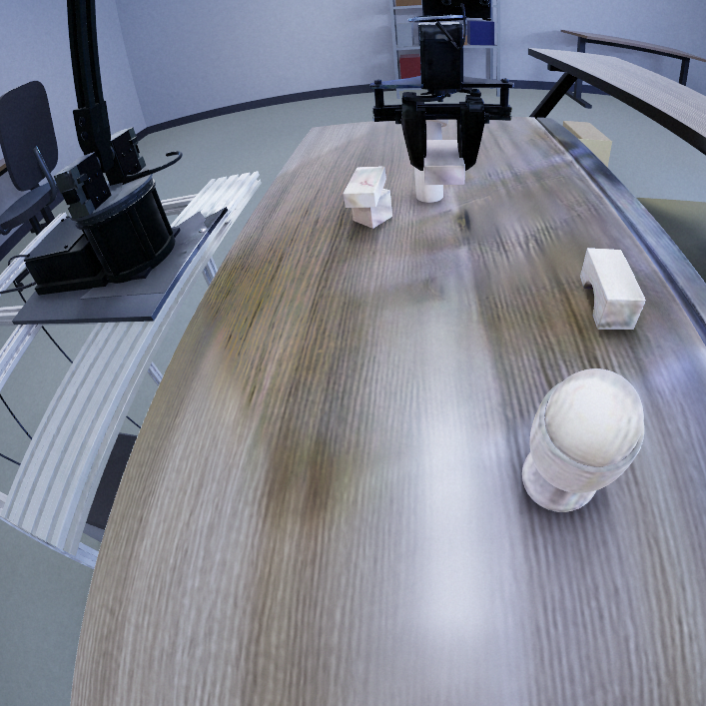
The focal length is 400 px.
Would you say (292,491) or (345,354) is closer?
(292,491)

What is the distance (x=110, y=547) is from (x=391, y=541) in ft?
0.551

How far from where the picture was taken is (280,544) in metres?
0.189

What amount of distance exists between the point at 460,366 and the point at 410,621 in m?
0.153

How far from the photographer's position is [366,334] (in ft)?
0.908

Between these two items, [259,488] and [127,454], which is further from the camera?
[127,454]

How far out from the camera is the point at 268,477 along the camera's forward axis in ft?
0.709

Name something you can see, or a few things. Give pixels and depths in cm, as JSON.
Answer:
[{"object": "flat block", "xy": [447, 157], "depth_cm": 25.9}, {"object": "egg cup", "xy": [565, 479], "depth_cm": 13.9}, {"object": "arch block", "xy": [615, 285], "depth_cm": 22.5}]

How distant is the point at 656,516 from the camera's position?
15.3 centimetres

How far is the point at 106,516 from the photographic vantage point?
0.470 m

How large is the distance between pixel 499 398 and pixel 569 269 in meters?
0.145

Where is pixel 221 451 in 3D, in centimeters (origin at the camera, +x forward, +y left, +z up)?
(23.2, 8.1, -6.1)

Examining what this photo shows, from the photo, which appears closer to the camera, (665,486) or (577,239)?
(665,486)

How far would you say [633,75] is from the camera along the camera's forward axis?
31.4 cm

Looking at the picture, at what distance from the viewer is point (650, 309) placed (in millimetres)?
242

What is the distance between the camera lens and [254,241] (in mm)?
387

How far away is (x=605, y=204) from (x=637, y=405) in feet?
1.080

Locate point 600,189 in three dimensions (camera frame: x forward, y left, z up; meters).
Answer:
(0.366, -0.280, 0.183)
